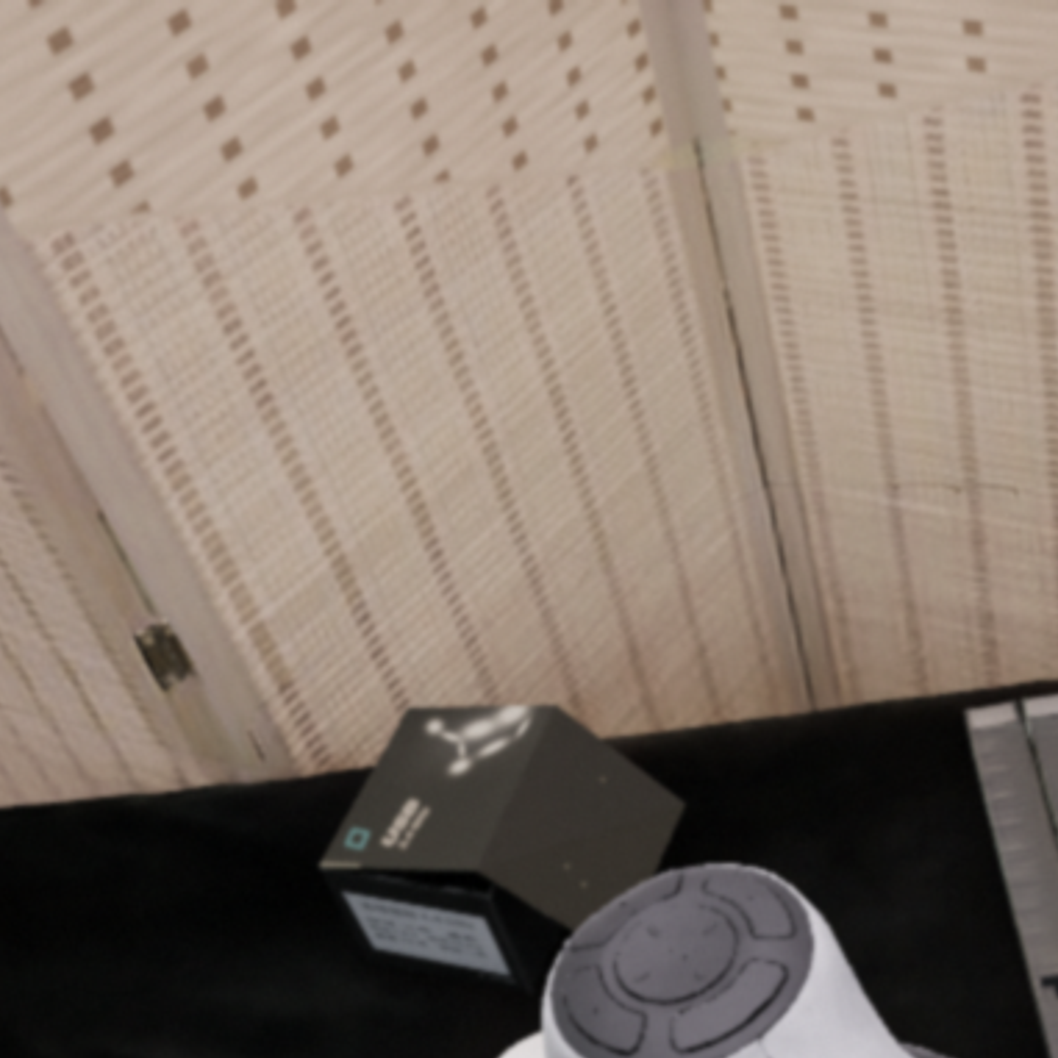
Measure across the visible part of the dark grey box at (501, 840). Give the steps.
Physical span ≈ 15.8 cm
Edges: (427, 974), (571, 717)
Span in the image = sqrt((571 - 427)^2 + (974 - 717)^2) = 295 px
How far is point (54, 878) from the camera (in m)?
1.017
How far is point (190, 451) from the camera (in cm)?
95.8
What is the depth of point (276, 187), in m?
0.953
